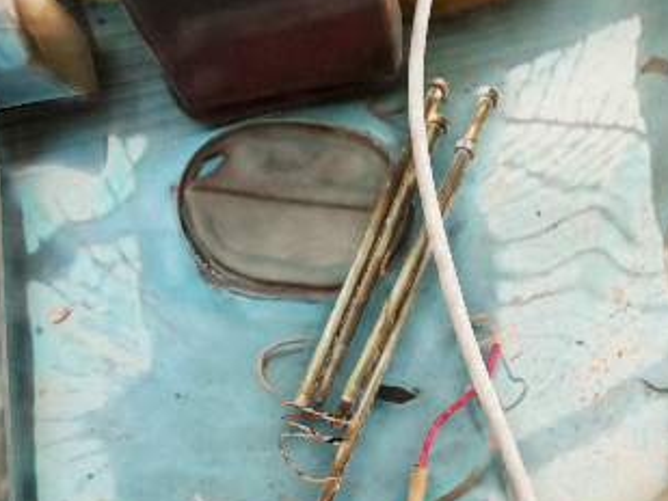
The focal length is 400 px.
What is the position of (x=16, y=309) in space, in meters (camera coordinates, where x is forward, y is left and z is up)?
(0.157, 0.097, -0.026)

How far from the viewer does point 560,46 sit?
14.3 cm

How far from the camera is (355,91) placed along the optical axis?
0.154m

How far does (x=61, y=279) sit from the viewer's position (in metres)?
0.157

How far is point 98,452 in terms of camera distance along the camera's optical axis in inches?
5.38

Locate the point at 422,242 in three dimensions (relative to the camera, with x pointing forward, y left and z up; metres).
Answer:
(0.123, -0.030, 0.000)

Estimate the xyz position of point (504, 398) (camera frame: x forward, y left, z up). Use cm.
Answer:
(11.2, -5.6, -4.8)

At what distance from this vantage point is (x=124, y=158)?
0.164 meters

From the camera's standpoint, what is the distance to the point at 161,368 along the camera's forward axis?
5.53 inches

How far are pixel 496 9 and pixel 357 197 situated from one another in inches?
3.05

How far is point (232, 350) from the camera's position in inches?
5.39

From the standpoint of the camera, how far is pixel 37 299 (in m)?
0.157

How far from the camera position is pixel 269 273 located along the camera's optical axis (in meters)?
0.144
